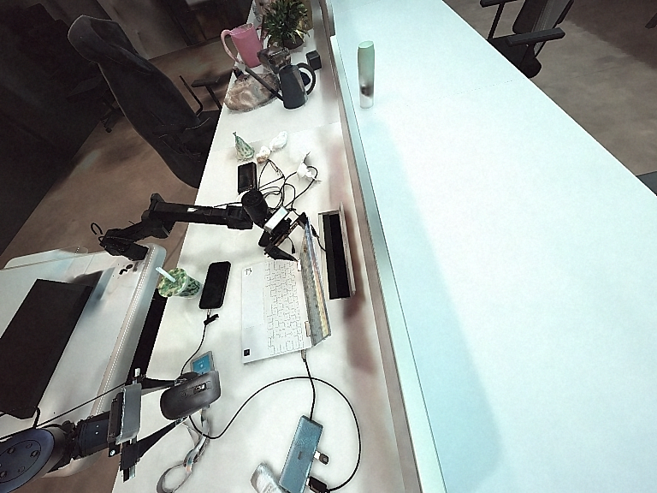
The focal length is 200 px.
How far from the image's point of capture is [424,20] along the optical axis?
1320 mm

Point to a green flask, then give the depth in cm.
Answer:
(369, 48), 81.2 cm

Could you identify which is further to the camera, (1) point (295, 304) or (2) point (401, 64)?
(2) point (401, 64)

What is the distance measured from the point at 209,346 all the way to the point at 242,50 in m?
1.81

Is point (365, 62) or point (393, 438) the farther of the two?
point (365, 62)

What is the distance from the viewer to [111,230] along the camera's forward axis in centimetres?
71.8

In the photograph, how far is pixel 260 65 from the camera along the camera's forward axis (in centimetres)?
147.2

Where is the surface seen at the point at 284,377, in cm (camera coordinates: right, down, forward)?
(-11.8, 34.8, 54.5)

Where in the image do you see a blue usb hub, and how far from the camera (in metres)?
(310, 440), 0.463 metres

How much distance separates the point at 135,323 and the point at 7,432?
401 mm

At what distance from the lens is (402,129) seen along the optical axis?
35.27 inches

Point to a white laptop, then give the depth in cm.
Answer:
(284, 320), 60.3 cm

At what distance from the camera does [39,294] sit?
31.44 inches

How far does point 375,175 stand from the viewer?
0.81 m

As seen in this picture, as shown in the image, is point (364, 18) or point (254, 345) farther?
point (364, 18)

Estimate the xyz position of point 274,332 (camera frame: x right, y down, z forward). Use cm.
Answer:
(-15.7, 24.9, 59.2)

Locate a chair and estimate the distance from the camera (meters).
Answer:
(199, 133), 1.628 meters

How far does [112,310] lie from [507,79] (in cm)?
187.3

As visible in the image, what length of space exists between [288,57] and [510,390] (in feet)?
6.17

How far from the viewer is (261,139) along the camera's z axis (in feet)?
3.46

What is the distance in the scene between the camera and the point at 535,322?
0.50m
